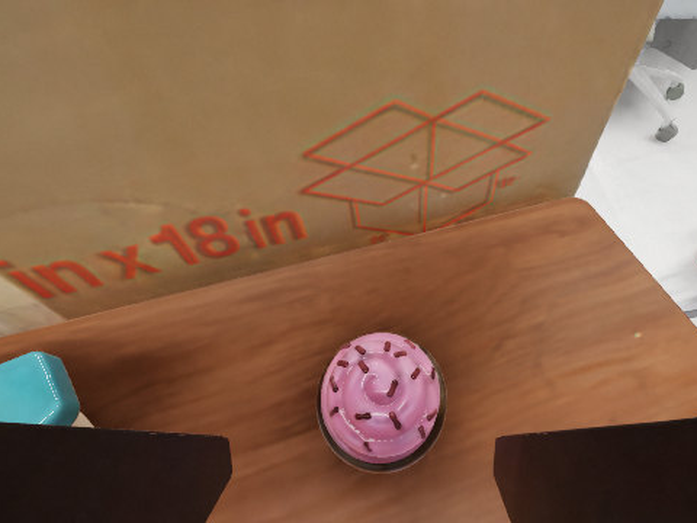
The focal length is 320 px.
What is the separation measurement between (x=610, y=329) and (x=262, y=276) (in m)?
0.191

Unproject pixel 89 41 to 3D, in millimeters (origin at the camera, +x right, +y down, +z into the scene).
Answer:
(-95, -82, 134)

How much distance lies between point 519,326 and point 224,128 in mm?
177

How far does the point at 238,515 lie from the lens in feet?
0.430

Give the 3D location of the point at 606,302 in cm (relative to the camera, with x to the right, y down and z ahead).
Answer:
(14.1, 2.3, 15.5)

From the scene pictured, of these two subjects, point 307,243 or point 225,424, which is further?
point 307,243

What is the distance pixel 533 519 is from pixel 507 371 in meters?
0.096

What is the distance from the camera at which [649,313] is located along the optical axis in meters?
0.149

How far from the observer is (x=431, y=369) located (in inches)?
4.41

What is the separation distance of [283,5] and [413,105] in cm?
7.3

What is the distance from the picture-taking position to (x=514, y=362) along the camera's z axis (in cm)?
14.6

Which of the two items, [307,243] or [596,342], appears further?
[307,243]

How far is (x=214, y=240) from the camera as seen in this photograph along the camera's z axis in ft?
0.683

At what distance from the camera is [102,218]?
18.6 centimetres

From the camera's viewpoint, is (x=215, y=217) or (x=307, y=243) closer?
(x=215, y=217)

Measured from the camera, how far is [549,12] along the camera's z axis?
14.5 cm

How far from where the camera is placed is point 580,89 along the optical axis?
175 mm
